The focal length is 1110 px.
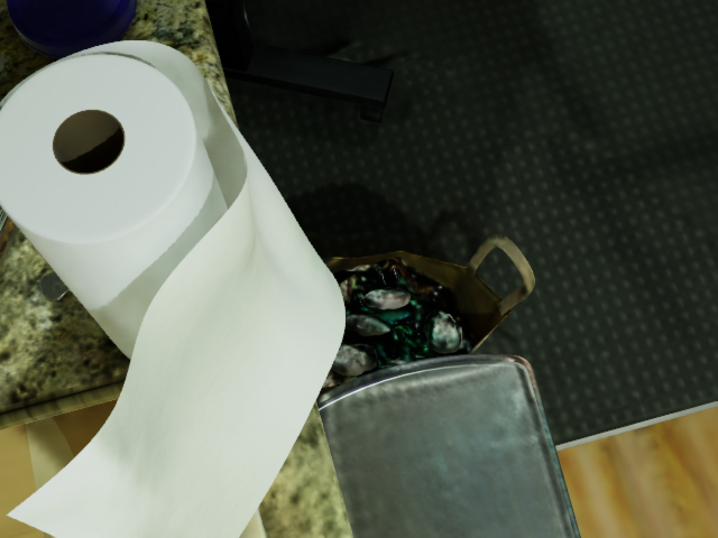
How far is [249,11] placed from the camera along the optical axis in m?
2.159

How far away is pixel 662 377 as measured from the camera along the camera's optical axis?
6.121ft

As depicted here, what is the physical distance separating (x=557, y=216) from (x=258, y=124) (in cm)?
57.5

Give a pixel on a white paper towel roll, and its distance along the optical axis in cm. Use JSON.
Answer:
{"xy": [203, 262], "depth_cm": 66.4}

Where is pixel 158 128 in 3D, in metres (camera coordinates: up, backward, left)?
(0.083, -0.654, 0.118)

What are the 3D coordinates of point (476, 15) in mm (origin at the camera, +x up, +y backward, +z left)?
(489, -2136, -225)

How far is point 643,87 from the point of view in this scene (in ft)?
6.771

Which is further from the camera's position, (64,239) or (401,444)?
(401,444)

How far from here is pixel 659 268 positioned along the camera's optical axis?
193.5cm

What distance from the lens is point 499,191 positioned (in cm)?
200.1

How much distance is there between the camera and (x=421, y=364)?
47.61 inches

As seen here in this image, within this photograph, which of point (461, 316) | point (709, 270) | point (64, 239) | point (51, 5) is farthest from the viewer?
point (709, 270)

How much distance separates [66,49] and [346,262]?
0.796m

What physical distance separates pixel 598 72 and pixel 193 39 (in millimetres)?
1242

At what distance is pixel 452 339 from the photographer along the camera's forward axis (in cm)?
165.2

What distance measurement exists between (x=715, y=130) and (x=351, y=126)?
2.180 ft

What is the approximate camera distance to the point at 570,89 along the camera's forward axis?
2.069m

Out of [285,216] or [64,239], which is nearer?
[64,239]
